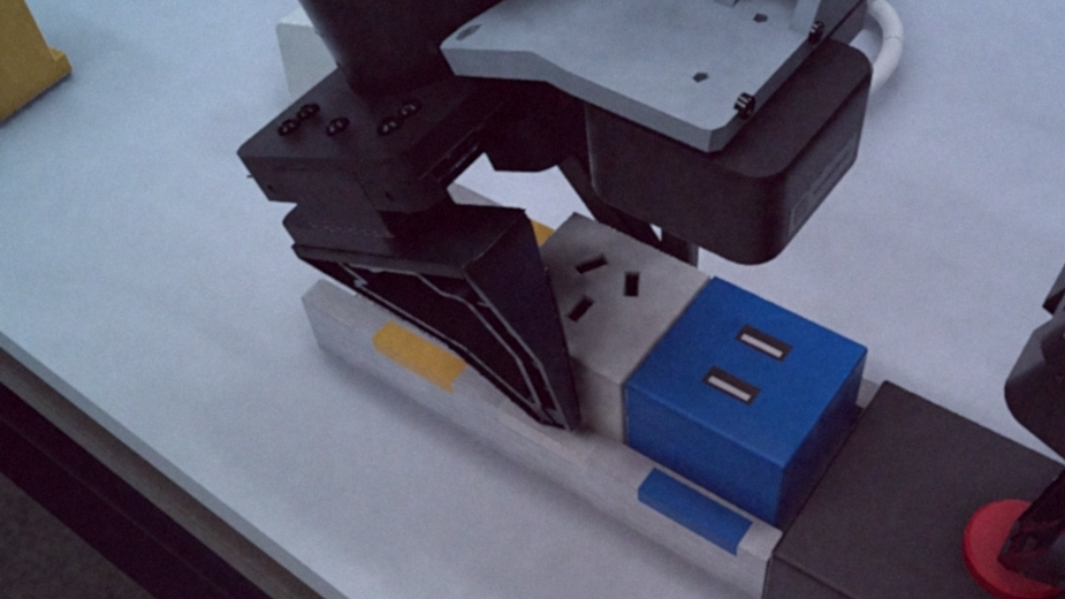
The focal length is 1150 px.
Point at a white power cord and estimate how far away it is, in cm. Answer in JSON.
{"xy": [880, 67], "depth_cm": 41.6}
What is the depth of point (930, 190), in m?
0.399
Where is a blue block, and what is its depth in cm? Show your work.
Pixel: (712, 388)
Opposite edges: (695, 483), (791, 311)
Size in the image = sqrt((791 - 695)^2 + (483 - 311)^2) = 197 px
True size: about 5.1 cm
Distance = focal length * true size / size in the image = 1150 * 5.1 / 197 = 29.8 cm
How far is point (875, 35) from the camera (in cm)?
45.4
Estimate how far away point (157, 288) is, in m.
0.387
